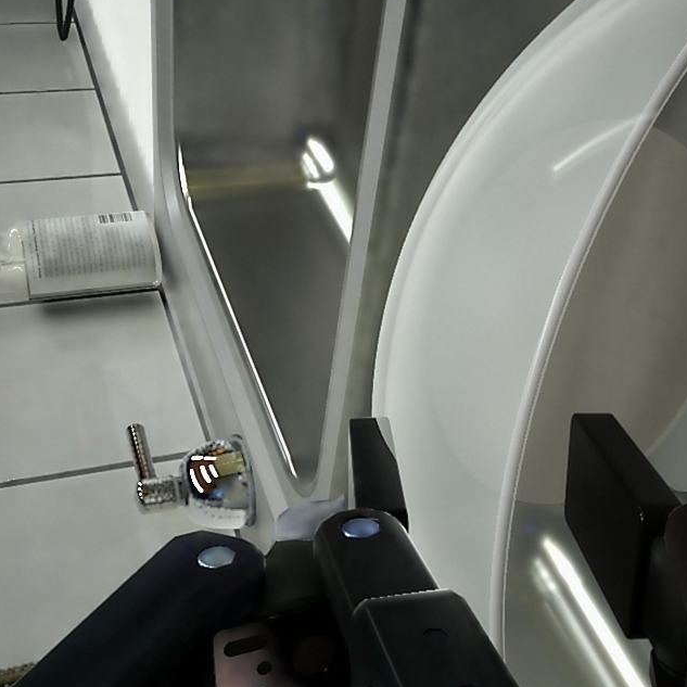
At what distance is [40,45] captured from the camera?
1.201m

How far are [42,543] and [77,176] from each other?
471 mm

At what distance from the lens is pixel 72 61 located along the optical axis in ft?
3.854

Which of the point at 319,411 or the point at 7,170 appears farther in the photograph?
the point at 7,170

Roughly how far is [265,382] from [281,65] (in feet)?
0.861

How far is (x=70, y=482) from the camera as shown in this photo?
0.659 m

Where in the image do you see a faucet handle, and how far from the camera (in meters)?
[155,490], 0.550 meters

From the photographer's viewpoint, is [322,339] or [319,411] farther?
[322,339]

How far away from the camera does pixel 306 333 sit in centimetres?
59.7

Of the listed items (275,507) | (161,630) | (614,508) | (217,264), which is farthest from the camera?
(217,264)

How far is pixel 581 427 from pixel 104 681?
3.72 inches

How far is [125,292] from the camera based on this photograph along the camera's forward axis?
2.725ft

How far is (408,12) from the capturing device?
295mm

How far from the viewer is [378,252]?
1.146ft

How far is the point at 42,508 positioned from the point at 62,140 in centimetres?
51.6

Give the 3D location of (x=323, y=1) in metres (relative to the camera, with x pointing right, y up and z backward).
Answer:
(-0.014, 0.240, -0.667)

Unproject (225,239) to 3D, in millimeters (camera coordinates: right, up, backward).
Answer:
(-84, 74, -669)

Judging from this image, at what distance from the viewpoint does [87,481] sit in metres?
0.661
